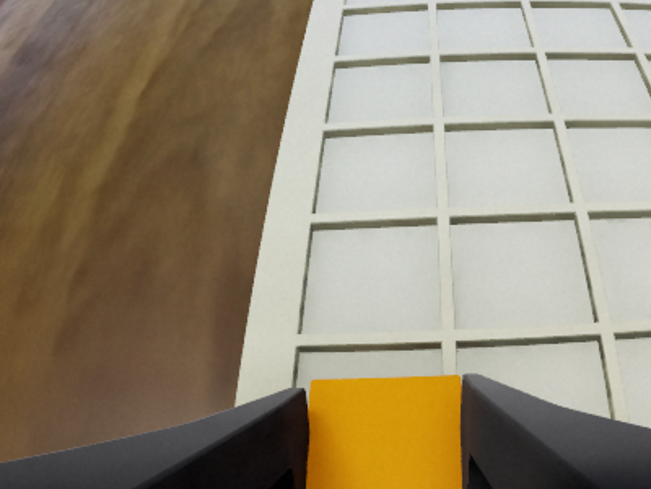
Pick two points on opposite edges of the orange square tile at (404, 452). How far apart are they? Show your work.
True span ~ 2.5 cm
Opposite edges: (307, 454), (460, 452)
Apparent span = sqrt((460 - 307)**2 + (454 - 452)**2) = 153 px
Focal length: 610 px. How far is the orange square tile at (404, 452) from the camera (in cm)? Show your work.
Depth = focal length * true span / apparent span = 610 * 2.5 / 153 = 10.0 cm
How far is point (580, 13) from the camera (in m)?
0.18
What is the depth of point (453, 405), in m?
0.10
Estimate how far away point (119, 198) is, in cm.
14.6
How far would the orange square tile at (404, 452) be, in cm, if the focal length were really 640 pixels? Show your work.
Depth = focal length * true span / apparent span = 640 * 2.5 / 153 = 10.5 cm
